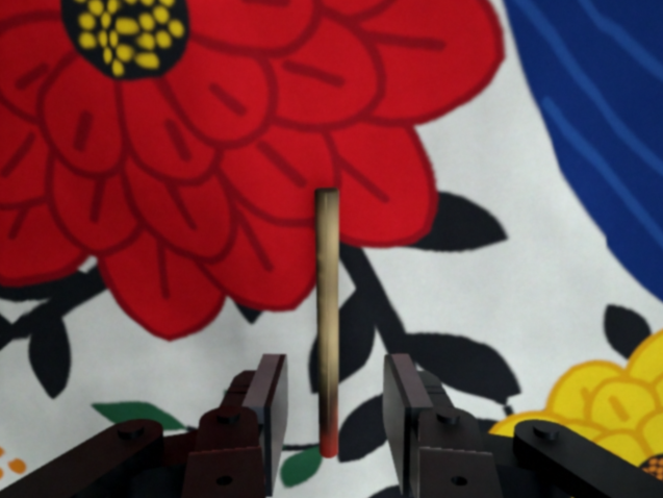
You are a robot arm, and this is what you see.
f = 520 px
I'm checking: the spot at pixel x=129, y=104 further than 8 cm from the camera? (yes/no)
yes
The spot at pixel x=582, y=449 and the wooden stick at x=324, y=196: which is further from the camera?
The wooden stick at x=324, y=196 is further.
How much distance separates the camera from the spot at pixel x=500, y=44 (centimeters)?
14.3 cm or so.
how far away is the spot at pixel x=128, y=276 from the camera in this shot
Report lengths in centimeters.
It's roughly 17.3 cm from the lens.
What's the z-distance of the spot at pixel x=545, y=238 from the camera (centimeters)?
I'd say 16.5 cm.
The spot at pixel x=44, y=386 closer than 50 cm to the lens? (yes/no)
yes
